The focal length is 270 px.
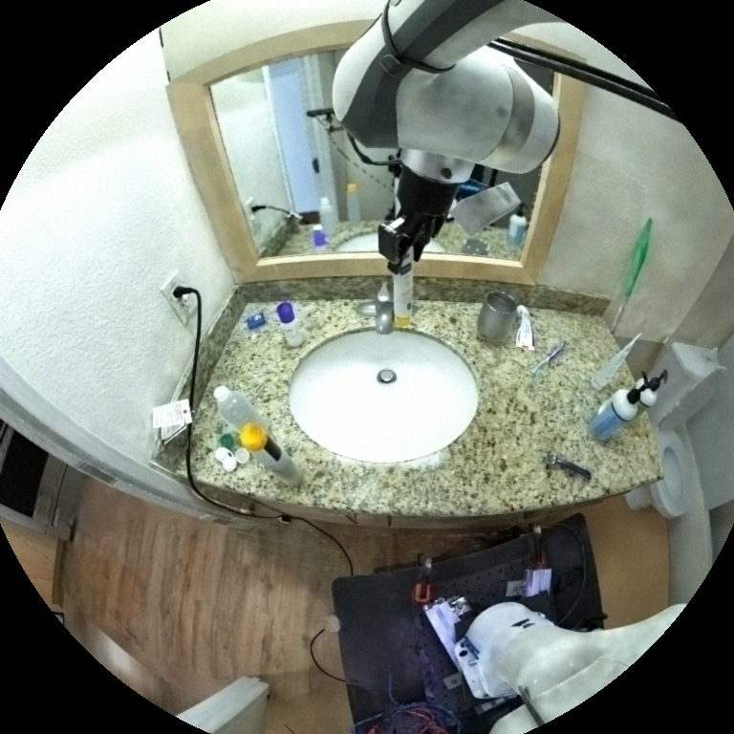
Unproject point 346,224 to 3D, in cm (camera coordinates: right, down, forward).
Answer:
(-4.9, -33.9, 59.1)

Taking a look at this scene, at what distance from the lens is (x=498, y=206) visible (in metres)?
0.249

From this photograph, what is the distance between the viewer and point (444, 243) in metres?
0.606

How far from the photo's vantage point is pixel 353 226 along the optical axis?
595 millimetres

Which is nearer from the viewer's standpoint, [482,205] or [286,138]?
[482,205]

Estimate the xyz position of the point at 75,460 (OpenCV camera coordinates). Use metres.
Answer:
(-0.647, 0.207, 0.336)

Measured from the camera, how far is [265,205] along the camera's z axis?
55.2 centimetres

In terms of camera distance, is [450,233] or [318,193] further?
[450,233]

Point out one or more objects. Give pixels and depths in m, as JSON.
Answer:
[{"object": "grey metal cup", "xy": [493, 314], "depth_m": 0.557}, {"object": "orange-capped bottle", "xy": [286, 468], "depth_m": 0.397}, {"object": "blue soap bottle", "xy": [604, 429], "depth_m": 0.418}]

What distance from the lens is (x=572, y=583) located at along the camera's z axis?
0.348m

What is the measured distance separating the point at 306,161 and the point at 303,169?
2.0 centimetres

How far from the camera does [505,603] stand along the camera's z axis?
0.327m

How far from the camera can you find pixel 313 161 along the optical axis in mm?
465

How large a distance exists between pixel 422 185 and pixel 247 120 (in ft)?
1.513

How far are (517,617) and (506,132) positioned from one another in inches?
23.51

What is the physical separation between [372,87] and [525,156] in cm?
12.4

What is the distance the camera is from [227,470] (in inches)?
18.82

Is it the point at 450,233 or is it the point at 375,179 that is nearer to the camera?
the point at 375,179
